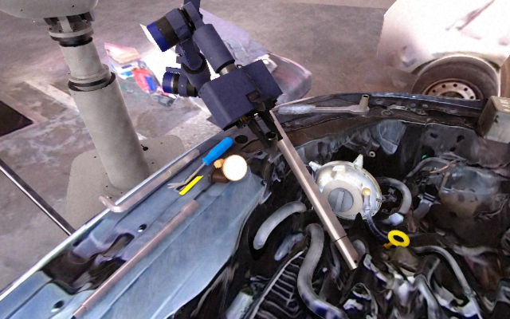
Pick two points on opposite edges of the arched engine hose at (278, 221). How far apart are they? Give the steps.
Actual size ≈ 15.6 cm
Edges: (253, 242), (301, 202)
Apparent size = √((301 − 253)² + (242 − 202)²) = 62 px
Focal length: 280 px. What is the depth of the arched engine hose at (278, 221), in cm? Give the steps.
Depth = focal length × actual size ÷ apparent size = 280 × 15.6 ÷ 62 = 70.5 cm
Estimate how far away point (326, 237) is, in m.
0.64
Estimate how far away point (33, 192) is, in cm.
101.9
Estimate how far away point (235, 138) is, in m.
0.75
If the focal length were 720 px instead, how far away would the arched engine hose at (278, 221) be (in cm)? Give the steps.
Depth = focal length × actual size ÷ apparent size = 720 × 15.6 ÷ 62 = 181.2 cm
